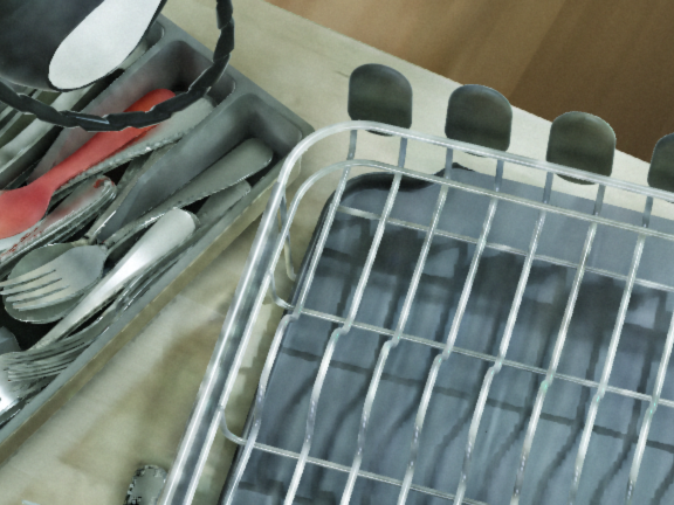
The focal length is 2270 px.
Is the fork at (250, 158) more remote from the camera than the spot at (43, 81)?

Yes.

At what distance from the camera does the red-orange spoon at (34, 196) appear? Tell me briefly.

The red-orange spoon at (34, 196) has a depth from the camera of 1.41 m.

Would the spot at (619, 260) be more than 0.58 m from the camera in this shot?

Yes.

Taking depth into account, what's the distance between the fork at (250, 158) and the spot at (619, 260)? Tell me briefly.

The distance of the fork at (250, 158) from the spot at (619, 260) is about 0.24 m.

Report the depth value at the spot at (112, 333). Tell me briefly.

The estimated depth of the spot at (112, 333) from the camera is 1.34 m.

